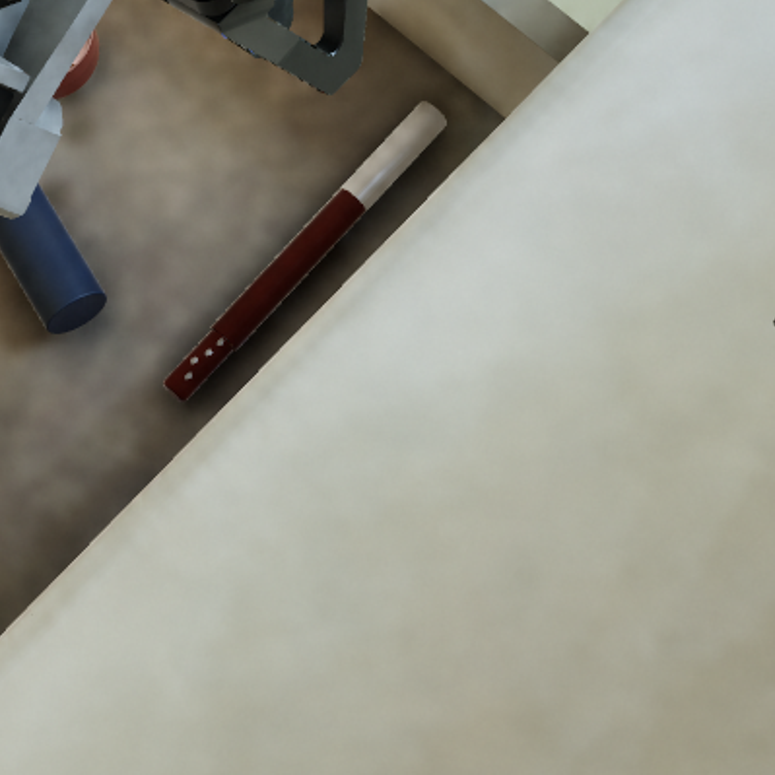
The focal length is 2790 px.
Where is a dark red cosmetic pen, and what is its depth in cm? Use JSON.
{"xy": [189, 373], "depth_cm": 89.4}
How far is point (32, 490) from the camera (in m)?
0.891
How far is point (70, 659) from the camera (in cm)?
73.8
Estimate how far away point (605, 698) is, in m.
0.730
